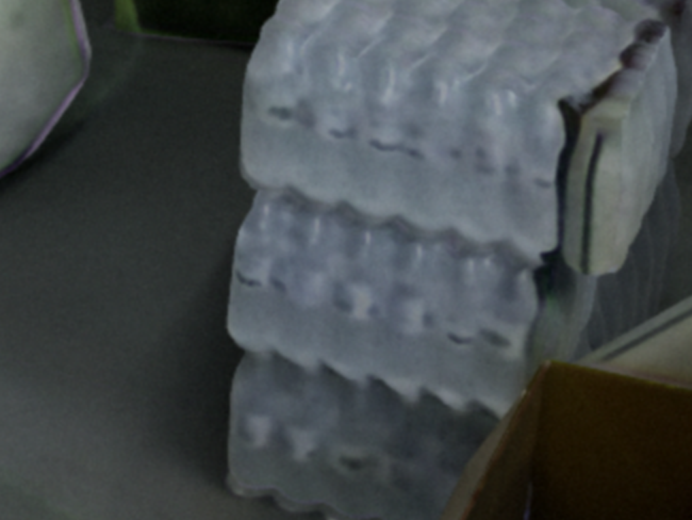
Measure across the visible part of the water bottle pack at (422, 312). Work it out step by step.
Physical size ≈ 40.3 cm
Edge pixels: (232, 264), (572, 351)
Apparent size = √((572 - 232)² + (351 - 264)²) = 351 px
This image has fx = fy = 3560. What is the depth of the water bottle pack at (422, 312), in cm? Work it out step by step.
Distance from the camera = focal length × physical size / apparent size = 3560 × 40.3 / 351 = 408.7 cm
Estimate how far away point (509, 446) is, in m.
3.915
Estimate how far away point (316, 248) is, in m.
4.050
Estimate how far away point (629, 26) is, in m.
3.991
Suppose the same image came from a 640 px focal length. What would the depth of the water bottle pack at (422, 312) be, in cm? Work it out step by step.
Distance from the camera = focal length × physical size / apparent size = 640 × 40.3 / 351 = 73.5 cm
